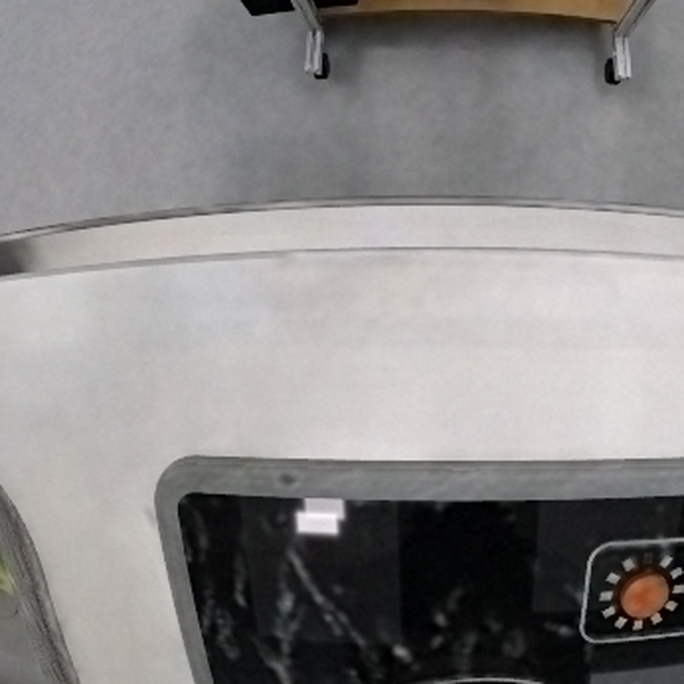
**Based on this photo, what's the distance between the surface at (113, 34) and the surface at (431, 544)?**
106.6 cm.

**I need to know which of the surface at (534, 66) and the surface at (572, 560) is farther from the camera.**
The surface at (534, 66).

**Give the depth of the surface at (661, 62) relative to the camera.**
68.1 cm.

**How far back from the lens is the surface at (431, 544)?**
11.5 cm.

**How far away from the viewer does the surface at (653, 598) sit?**
10.3 cm.

**Next: the surface at (113, 34) or the surface at (303, 451), which is closer to the camera?**
The surface at (303, 451).

